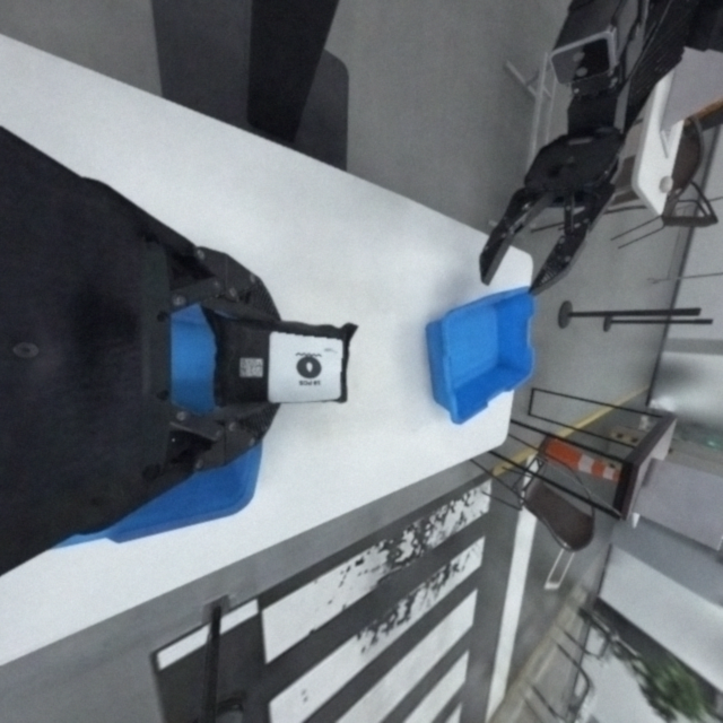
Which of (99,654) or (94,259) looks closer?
(94,259)

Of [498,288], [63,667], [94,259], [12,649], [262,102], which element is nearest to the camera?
[94,259]

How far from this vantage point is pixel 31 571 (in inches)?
9.02

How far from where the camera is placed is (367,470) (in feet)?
1.445

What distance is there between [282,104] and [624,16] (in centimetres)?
77.7

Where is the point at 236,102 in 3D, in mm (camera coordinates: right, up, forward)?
(-382, 794, 653)

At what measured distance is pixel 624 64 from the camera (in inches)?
7.26

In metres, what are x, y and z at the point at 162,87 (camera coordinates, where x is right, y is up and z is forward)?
(-0.544, 0.748, 0.582)

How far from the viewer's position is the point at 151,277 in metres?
0.062

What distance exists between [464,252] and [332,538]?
5.570 ft

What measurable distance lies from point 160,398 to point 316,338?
0.126 m

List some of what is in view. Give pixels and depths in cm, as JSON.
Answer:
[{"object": "table", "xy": [647, 146], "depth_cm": 97.6}, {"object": "black packet", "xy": [295, 346], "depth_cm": 17.3}, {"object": "blue bin", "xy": [478, 339], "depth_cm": 55.2}]

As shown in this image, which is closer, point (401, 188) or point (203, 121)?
point (203, 121)

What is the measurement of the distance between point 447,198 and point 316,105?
0.983m

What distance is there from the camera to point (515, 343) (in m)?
0.567

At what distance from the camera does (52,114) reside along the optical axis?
19.2 centimetres

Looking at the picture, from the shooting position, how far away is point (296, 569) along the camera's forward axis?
4.186 ft

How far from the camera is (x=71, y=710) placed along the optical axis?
861 millimetres
